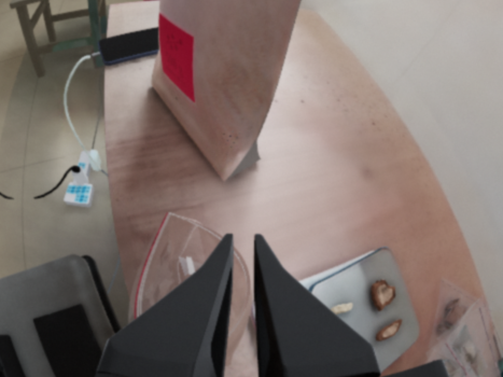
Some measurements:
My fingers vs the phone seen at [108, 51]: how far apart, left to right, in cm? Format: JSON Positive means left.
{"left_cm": 21.6}
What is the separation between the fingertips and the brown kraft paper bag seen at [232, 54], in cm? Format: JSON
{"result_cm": 12.8}
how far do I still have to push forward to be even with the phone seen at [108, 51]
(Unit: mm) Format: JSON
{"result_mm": 304}
